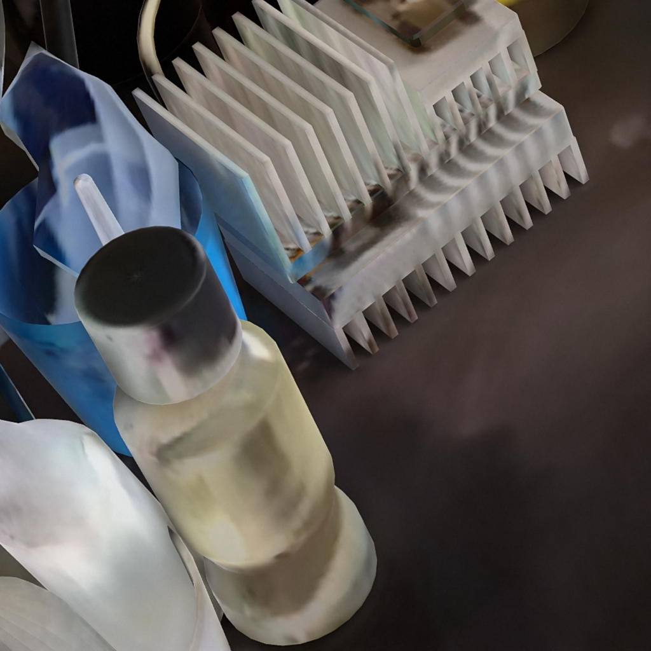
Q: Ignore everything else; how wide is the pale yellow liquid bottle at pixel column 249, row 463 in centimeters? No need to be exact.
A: 4 centimetres
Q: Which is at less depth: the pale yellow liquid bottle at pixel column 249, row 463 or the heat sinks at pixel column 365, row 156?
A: the pale yellow liquid bottle
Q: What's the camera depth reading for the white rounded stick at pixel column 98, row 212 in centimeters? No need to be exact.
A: 58 centimetres
